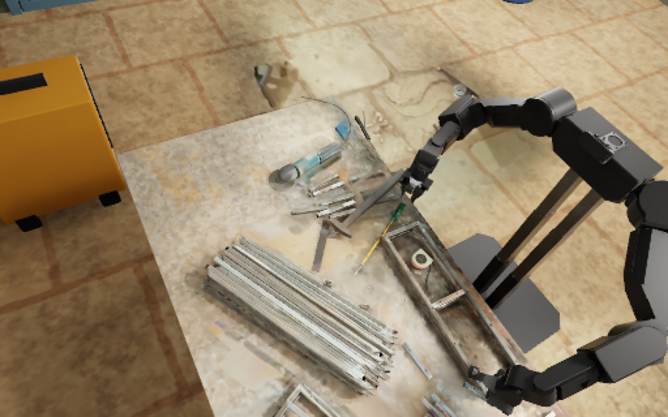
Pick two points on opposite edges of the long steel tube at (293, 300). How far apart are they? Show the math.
Actual span ≈ 58.9 cm
Opposite edges: (224, 252), (382, 362)
Span in pixels = √((382 − 224)² + (362 − 252)²) = 193 px
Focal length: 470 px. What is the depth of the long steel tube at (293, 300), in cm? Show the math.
Depth = focal length × actual span ÷ span in pixels = 470 × 58.9 ÷ 193 = 143.4 cm
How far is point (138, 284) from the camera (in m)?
2.335
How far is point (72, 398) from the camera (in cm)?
200.5
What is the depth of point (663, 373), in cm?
240.7
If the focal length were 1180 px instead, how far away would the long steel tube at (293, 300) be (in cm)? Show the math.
Depth = focal length × actual span ÷ span in pixels = 1180 × 58.9 ÷ 193 = 360.1 cm
